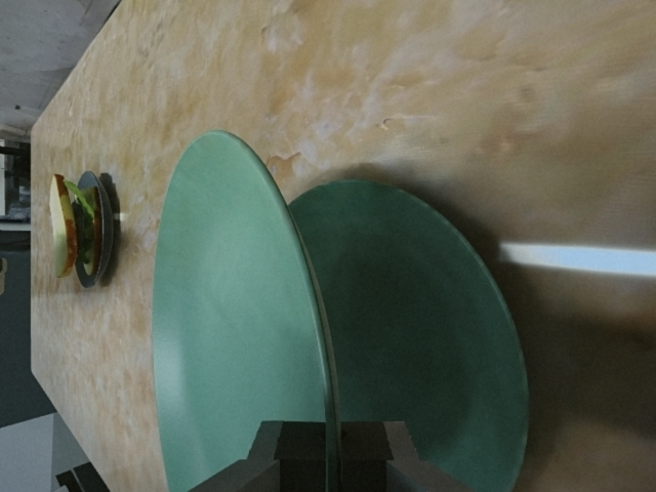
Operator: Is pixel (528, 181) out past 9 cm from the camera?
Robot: yep
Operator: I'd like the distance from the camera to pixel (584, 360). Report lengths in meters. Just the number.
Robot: 0.133
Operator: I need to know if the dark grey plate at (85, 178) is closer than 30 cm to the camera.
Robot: nope
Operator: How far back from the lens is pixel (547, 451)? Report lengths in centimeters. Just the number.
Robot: 14.1
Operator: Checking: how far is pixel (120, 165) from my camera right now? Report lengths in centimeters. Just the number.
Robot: 49.1
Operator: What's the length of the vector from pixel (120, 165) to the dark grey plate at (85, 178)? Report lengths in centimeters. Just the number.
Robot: 10.4
